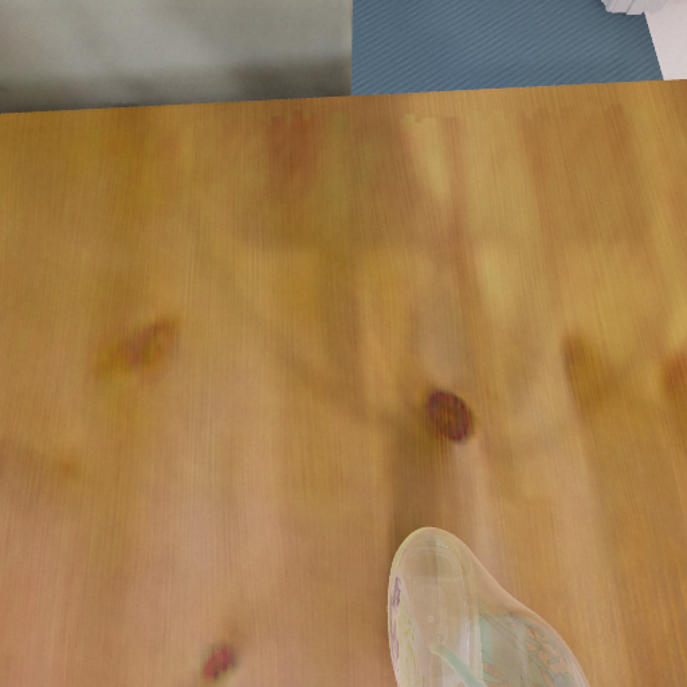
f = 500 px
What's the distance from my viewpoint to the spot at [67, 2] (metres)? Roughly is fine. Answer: 0.26
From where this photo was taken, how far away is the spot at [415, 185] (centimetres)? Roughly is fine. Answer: 28
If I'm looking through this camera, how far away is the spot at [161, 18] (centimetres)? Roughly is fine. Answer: 27
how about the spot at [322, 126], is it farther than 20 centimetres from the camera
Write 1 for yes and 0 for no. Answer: 1
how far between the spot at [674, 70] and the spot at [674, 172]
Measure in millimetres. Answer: 1250
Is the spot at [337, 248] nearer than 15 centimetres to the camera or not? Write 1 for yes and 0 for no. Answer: 0
